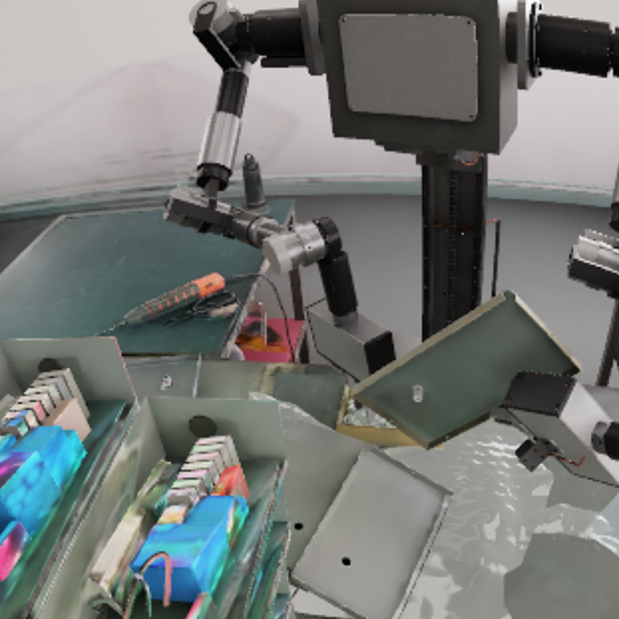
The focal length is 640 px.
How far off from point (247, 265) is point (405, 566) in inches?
35.29

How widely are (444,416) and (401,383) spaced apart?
0.083 metres

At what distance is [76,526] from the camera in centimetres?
37.2

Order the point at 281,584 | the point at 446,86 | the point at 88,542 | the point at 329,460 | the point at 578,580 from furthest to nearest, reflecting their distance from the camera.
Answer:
the point at 446,86 > the point at 329,460 > the point at 578,580 > the point at 281,584 > the point at 88,542

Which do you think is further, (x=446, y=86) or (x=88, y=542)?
(x=446, y=86)

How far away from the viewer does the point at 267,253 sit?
834 millimetres

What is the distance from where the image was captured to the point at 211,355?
1.217m

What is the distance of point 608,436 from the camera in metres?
0.582

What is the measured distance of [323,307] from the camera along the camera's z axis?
0.951 m

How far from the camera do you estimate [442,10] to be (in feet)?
3.052

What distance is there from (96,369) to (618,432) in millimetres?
480

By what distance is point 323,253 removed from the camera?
0.829 meters

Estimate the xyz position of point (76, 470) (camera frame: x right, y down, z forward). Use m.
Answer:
(-0.157, 0.105, 0.403)

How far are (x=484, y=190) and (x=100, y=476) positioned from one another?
113.5 cm

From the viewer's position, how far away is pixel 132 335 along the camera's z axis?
130.3cm

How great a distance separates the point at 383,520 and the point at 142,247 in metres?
1.115

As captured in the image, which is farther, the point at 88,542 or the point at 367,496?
the point at 367,496

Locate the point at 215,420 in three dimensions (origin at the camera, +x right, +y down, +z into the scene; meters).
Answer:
(-0.072, 0.086, 0.486)

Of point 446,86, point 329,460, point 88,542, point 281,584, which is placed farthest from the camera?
point 446,86

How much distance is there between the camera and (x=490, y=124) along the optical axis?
99.9 centimetres

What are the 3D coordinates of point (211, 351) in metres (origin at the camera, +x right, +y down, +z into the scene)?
(-0.186, 0.079, 1.221)

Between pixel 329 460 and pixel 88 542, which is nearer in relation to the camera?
pixel 88 542

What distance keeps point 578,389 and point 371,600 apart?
0.361 metres
